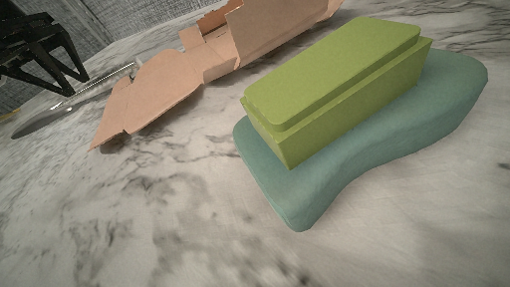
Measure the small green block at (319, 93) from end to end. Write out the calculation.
Real size ≈ 6.3 cm
Edges: (260, 134), (419, 26)
Apparent size = √((419 - 260)² + (134 - 26)²) = 192 px
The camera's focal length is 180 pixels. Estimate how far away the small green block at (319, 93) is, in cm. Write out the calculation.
Distance = focal length · real size / apparent size = 180 · 6.3 / 192 = 5.9 cm
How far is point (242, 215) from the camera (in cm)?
9.9
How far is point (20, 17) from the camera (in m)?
0.244
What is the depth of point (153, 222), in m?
0.117
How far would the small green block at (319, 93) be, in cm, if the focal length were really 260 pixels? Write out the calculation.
Distance = focal length · real size / apparent size = 260 · 6.3 / 192 = 8.5 cm
